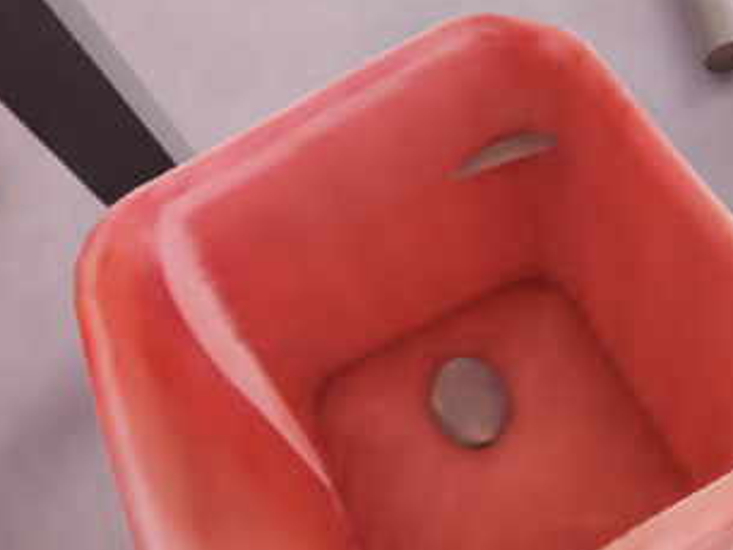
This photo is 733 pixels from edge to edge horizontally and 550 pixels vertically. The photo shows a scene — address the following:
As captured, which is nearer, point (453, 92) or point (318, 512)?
point (453, 92)

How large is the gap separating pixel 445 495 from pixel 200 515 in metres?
0.16

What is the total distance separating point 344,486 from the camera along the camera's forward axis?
0.39 meters

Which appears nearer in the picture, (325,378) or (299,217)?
(299,217)

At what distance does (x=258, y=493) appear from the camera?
30.8cm

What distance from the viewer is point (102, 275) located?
0.28 m

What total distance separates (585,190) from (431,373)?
137 mm

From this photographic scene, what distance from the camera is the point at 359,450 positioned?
0.40 meters

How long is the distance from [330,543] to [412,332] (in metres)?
0.12

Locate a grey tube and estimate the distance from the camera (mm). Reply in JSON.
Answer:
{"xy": [717, 3], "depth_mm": 471}

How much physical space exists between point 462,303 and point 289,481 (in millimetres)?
136

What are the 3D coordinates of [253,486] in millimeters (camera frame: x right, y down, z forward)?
(-44, 82, 308)

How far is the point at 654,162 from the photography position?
23.9cm

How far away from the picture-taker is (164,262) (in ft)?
1.01

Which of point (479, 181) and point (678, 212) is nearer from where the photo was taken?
point (678, 212)

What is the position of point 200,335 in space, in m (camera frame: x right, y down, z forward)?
(-0.070, 0.025, 0.334)

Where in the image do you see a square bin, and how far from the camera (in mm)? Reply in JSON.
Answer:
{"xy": [441, 176], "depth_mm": 337}

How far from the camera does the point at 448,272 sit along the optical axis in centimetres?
39.3

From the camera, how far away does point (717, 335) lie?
0.25 metres
